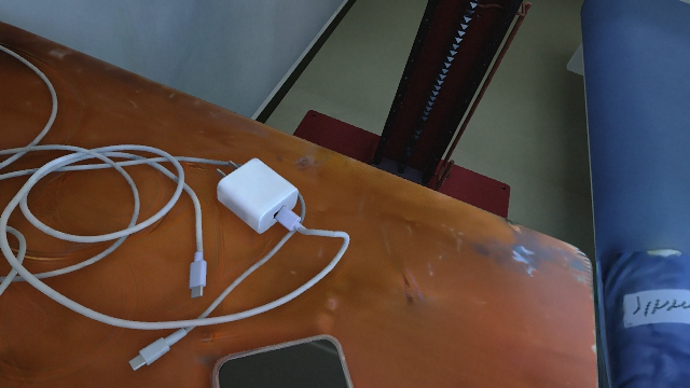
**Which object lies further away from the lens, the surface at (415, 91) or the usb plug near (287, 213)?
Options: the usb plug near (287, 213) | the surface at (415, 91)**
the surface at (415, 91)

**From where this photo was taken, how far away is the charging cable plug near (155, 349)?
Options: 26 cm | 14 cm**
26 cm

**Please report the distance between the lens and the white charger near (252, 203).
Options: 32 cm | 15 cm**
32 cm

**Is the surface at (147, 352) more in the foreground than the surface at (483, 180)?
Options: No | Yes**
Yes

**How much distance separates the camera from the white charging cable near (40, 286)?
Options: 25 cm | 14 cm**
25 cm

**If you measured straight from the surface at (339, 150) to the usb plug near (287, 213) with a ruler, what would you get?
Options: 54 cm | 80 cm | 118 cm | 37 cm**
80 cm

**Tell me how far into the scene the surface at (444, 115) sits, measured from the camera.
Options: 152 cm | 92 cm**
92 cm

